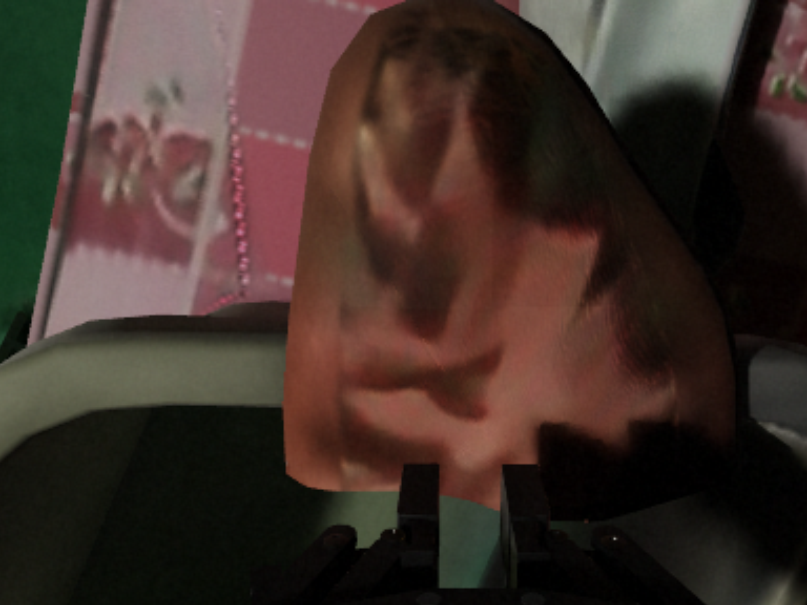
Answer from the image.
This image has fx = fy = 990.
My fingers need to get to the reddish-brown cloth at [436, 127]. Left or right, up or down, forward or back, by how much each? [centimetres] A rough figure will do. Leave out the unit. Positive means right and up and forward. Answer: -1, +7, +7
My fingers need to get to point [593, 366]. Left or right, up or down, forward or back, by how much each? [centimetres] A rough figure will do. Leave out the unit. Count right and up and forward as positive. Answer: +3, +1, +6
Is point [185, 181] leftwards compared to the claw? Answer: Yes
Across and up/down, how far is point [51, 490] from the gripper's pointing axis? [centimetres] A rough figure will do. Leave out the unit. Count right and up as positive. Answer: -16, -9
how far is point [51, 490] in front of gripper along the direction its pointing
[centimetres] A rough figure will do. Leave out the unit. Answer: 16
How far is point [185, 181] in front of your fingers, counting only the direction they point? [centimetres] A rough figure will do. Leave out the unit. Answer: 35
